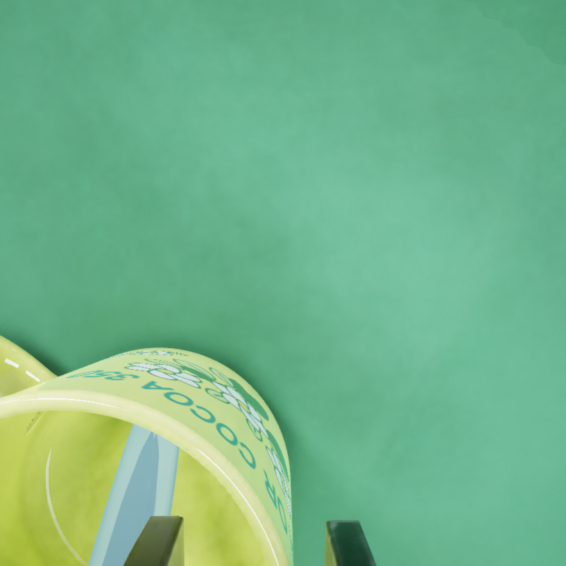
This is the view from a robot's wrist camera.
For point (x=177, y=560) versus point (x=368, y=519), closer to the camera is point (x=177, y=560).
The image puts point (x=358, y=422) at a depth of 213 millimetres.
A straight line from point (x=225, y=98) to point (x=245, y=563) would be 146 millimetres long.
